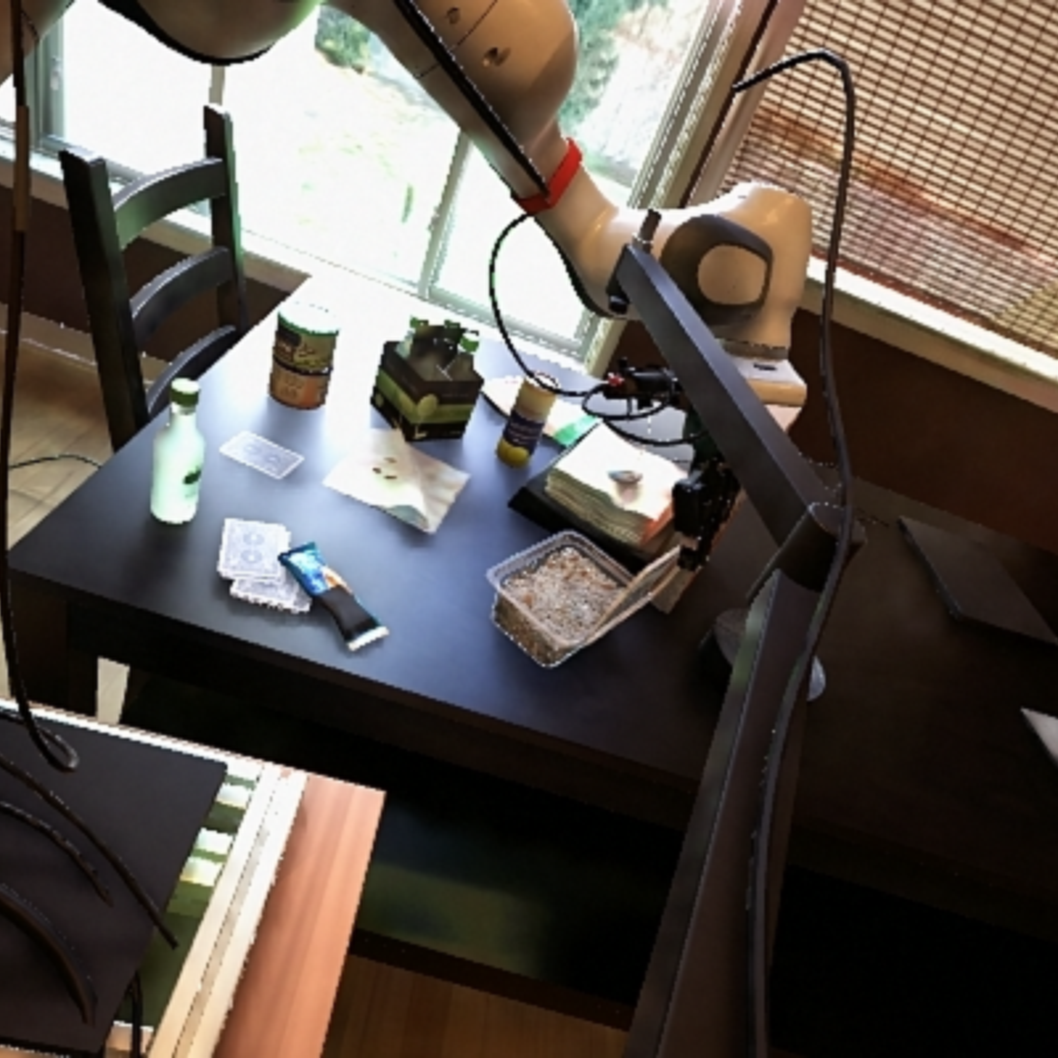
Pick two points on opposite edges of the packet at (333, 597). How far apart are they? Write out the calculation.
Real size ≈ 13.6 cm
Edges: (293, 550), (370, 640)
Size in pixels = √((370 - 293)² + (640 - 550)²) = 118 px
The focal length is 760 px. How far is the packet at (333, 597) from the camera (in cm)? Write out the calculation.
Distance = focal length × real size / size in pixels = 760 × 13.6 / 118 = 87.6 cm
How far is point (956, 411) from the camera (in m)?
2.142
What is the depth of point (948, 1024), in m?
1.047
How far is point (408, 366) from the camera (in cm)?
109.9
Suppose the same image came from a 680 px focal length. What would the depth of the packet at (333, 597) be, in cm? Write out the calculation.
Distance = focal length × real size / size in pixels = 680 × 13.6 / 118 = 78.4 cm
